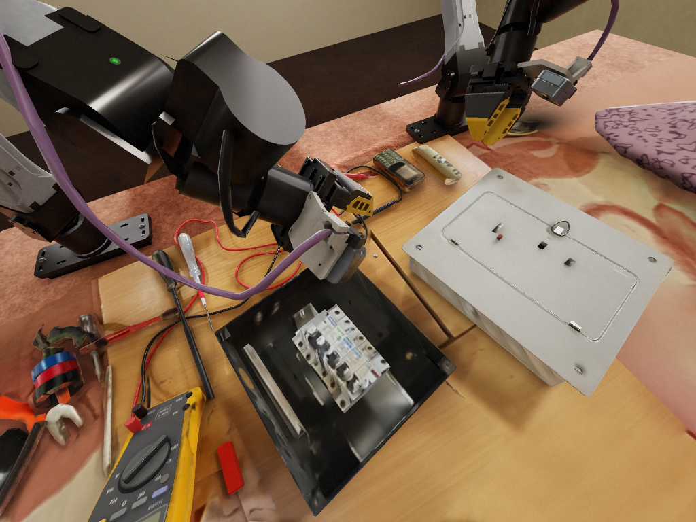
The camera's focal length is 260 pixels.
<question>Depth to the beige remote control located at (x=440, y=168), please. Tell me briefly.</question>
<answer>550mm or so.</answer>
<question>What's the depth to the grey box cover located at (x=520, y=286)? Tell me briefly.</question>
<answer>Around 344mm.</answer>
<question>Taking depth into account, what's the distance between the pliers located at (x=13, y=408) and the beige remote control located at (x=440, y=168)? Tell me briefly.</question>
<answer>Around 774mm.</answer>
<question>For the log: distance between the yellow multimeter located at (x=164, y=437) and pixel (x=160, y=331)? Tell me briefly.</question>
<answer>Approximately 177mm.</answer>
<question>Between the pliers located at (x=13, y=408) and the yellow multimeter located at (x=164, y=437), what's closest to the camera? Answer in a sentence.</question>
<answer>That would be the yellow multimeter.</answer>
<question>What distance separates pixel (x=397, y=347) from the grey box cover located at (x=520, y=286)? Answer in a sentence.</question>
<answer>It's about 184mm.</answer>
<question>Need the farther of pixel (x=34, y=448) and pixel (x=651, y=153) from the camera. Tell me briefly.</question>
<answer>Pixel (x=651, y=153).</answer>
<question>How far from pixel (x=366, y=439) is pixel (x=552, y=319)? Tell me briefly.</question>
<answer>About 272mm apart.</answer>
